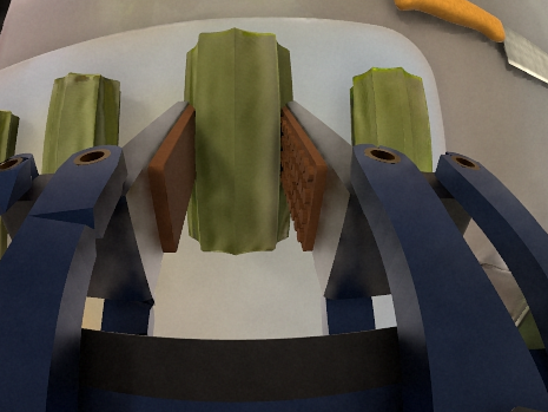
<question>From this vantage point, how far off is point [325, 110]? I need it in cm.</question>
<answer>Somewhere near 14.4 cm.</answer>
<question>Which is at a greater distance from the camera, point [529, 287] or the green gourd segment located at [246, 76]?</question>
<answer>the green gourd segment located at [246, 76]</answer>
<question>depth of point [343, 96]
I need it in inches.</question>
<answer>Maybe 5.7 in.</answer>
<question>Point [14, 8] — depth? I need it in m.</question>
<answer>Point [14, 8] sits about 0.137 m away.</answer>
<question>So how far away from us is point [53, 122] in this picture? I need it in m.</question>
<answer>Around 0.095 m.</answer>
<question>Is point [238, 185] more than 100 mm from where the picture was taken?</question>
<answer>No</answer>
